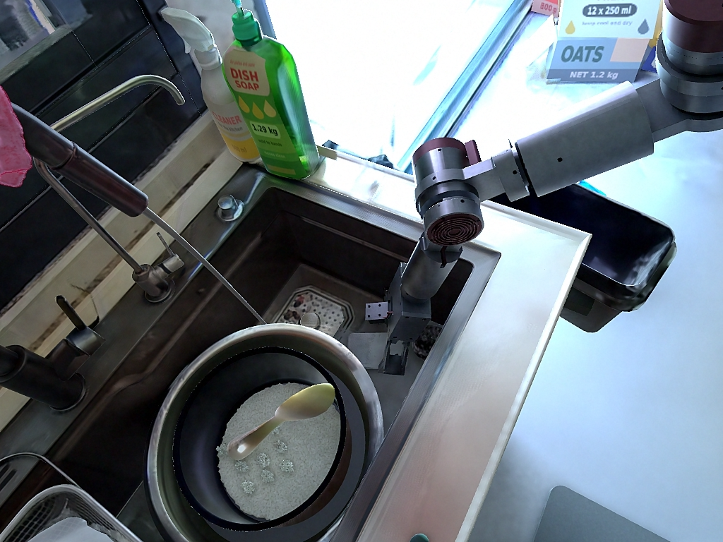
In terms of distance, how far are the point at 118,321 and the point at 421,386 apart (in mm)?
430

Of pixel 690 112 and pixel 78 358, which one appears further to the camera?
pixel 78 358

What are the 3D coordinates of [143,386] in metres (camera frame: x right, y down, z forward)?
(-0.313, 0.166, 0.664)

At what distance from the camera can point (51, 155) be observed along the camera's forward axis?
1.259 feet

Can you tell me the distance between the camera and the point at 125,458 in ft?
2.259

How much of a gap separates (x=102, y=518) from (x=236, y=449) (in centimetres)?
18.5

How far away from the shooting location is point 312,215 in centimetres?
76.1

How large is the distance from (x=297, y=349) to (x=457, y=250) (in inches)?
14.64

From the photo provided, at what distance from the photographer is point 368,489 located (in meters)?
0.494

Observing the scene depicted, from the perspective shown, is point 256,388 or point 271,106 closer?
point 271,106

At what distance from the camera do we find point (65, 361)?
22.20 inches

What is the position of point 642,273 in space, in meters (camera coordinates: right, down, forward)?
(0.446, 0.004, 0.733)

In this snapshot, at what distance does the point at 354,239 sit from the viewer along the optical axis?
2.455ft

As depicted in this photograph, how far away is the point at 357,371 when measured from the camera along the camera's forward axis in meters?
0.691

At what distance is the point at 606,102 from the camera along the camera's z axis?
1.362 ft

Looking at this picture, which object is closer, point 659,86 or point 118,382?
point 659,86

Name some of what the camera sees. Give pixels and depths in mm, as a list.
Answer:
- dark grey tap (37,378): 531 mm
- thin steel tap spout (106,98): 477 mm
- grey tap handle (90,337): 579 mm
- steel wire basket (51,512): 551 mm
- pale yellow spoon (299,404): 614 mm
- dark tap spout (109,187): 431 mm

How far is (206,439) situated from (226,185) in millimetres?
399
